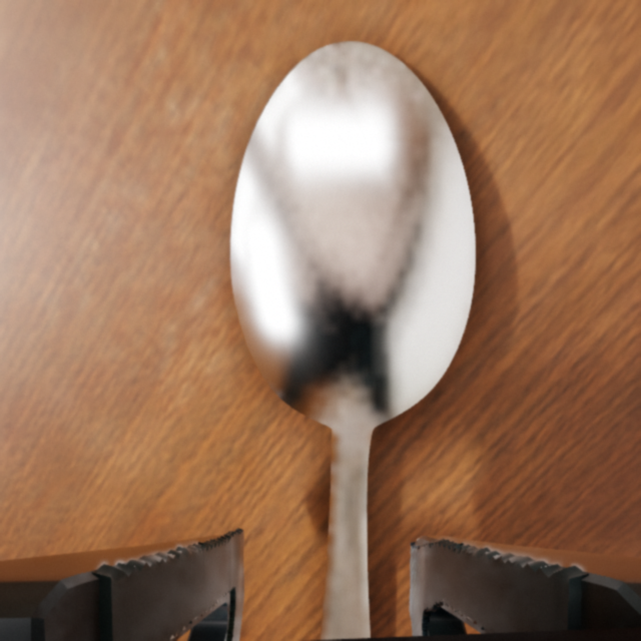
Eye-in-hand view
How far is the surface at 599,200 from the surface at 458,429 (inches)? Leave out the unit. 2.1
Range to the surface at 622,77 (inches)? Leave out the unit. 3.7
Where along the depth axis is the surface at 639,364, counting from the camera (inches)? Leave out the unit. 4.5
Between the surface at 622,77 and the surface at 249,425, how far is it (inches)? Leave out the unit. 3.7
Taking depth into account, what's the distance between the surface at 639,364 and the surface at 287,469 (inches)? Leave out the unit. 3.0
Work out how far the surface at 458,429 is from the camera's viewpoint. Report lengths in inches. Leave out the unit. 4.8
